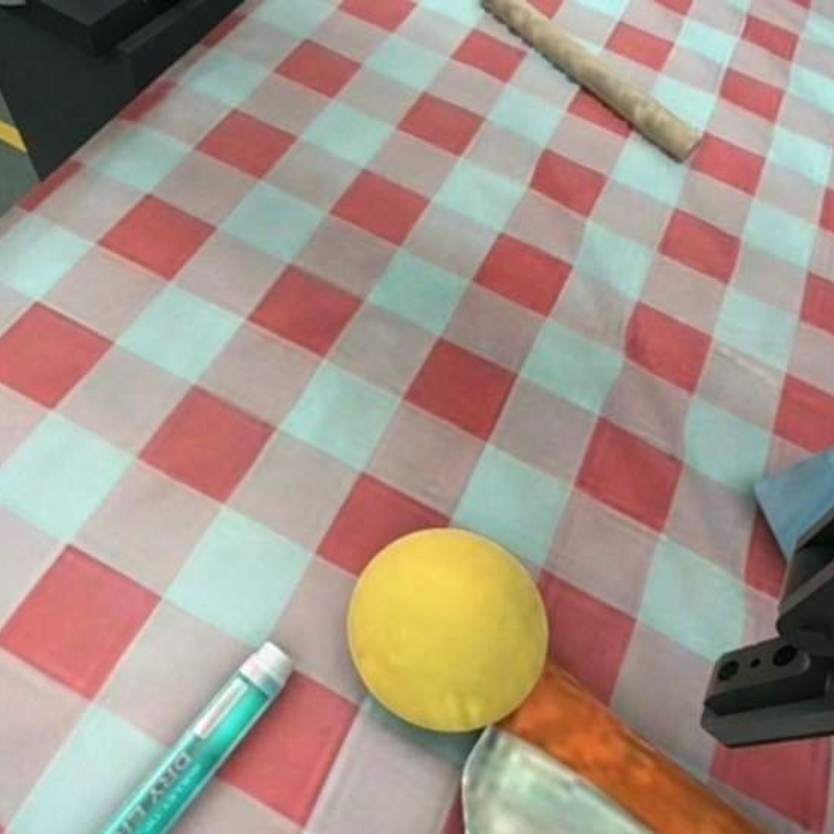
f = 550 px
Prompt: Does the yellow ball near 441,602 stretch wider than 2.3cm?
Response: Yes

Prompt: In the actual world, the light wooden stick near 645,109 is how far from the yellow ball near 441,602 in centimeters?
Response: approx 35.1cm

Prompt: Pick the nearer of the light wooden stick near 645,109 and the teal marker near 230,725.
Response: That would be the teal marker.

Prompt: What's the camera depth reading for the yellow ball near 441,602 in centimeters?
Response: Roughly 14.9cm from the viewpoint.

